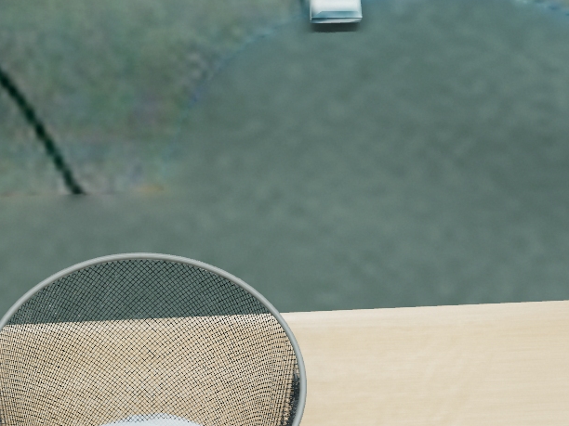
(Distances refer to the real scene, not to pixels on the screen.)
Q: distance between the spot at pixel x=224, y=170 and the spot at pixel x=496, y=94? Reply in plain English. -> My estimate is 1.3 feet.
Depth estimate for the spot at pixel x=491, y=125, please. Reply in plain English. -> 9.7 feet.
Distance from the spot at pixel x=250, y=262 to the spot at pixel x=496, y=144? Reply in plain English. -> I get 1.2 feet.
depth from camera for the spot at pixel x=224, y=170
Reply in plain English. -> Depth: 9.5 feet.
